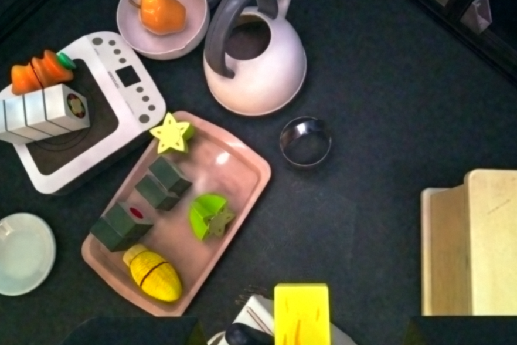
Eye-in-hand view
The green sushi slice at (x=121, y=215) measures 5.0 centimeters across.
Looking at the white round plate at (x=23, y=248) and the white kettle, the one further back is the white round plate.
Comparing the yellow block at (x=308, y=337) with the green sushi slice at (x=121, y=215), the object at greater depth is the green sushi slice.
